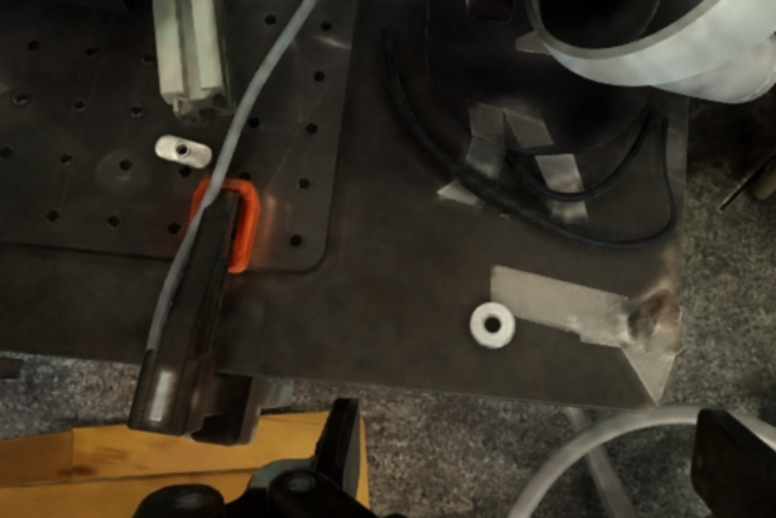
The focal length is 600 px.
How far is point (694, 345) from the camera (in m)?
1.026
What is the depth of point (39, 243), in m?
0.249
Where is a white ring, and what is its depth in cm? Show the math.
Pixel: (504, 318)
Edges: (492, 302), (492, 348)
Span in pixels = 348 - 302 = 46 px
Physical span ~ 2.0 cm
Distance = focal length * physical span / span in pixels = 600 * 2.0 / 46 = 26.1 cm
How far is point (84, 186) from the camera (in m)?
0.255
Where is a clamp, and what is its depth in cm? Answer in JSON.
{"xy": [194, 410], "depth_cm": 21.2}
